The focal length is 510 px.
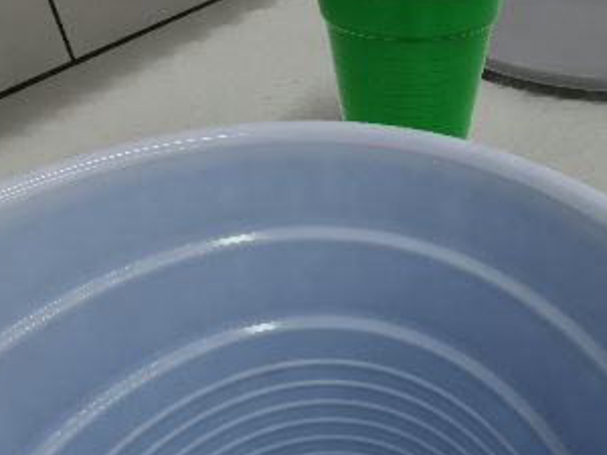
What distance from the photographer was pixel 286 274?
81 millimetres

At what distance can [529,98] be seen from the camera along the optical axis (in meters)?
0.310

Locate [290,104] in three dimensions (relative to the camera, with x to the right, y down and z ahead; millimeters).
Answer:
(-4, -82, 332)

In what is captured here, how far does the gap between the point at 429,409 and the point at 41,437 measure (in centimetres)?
5.5

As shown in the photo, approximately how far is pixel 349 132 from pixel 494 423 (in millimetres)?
48

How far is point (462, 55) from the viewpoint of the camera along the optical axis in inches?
7.31

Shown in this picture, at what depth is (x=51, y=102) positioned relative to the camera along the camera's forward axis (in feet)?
1.190

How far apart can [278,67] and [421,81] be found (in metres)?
0.210

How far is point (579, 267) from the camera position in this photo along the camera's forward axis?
2.13 inches

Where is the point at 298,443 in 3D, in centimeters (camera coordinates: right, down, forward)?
(0.1, 4.0, 10.2)

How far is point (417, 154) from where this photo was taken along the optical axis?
65 mm

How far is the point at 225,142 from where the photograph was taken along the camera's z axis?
70 mm

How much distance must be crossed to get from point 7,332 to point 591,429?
0.230ft

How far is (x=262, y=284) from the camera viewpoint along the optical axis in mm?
82

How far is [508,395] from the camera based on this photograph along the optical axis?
70mm

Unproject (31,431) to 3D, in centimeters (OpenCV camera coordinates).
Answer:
(-3.2, 2.5, 7.4)
